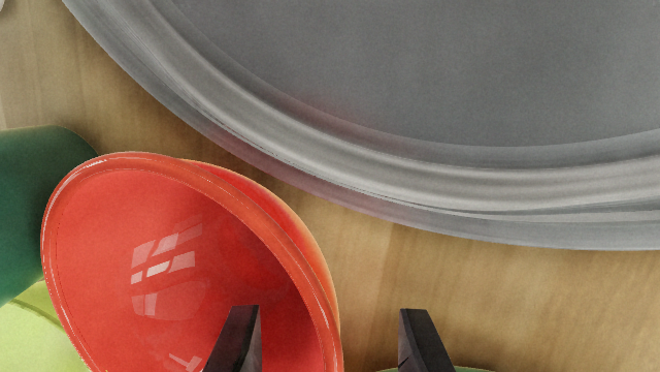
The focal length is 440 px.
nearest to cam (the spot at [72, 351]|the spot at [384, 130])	spot at [384, 130]
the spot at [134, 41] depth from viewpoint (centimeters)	15.5
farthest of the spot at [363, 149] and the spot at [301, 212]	spot at [301, 212]
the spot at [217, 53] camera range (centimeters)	15.4
